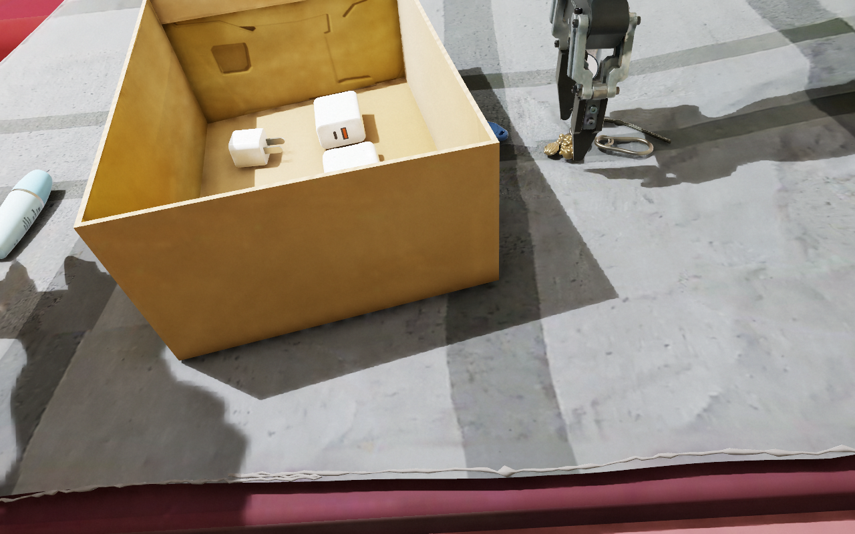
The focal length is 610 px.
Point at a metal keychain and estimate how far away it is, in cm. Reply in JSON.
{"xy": [608, 147], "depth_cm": 48.9}
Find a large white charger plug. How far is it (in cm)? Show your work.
Location: (332, 111)
Opposite edges: (316, 124), (361, 115)
Span in pixels = sqrt((361 - 316)^2 + (124 - 115)^2) = 46 px
True span ≈ 4.0 cm
Depth = focal length * true span / span in pixels = 610 * 4.0 / 46 = 53.0 cm
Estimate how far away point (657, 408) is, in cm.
33.1
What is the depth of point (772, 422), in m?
0.317
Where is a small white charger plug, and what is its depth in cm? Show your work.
Location: (254, 151)
Opposite edges: (255, 128), (258, 165)
Span in pixels = sqrt((258 - 255)^2 + (165 - 128)^2) = 37 px
True span ≈ 3.1 cm
Depth = focal length * true span / span in pixels = 610 * 3.1 / 37 = 51.1 cm
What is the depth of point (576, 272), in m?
0.406
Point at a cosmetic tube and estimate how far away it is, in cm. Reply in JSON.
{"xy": [11, 221], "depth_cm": 49.3}
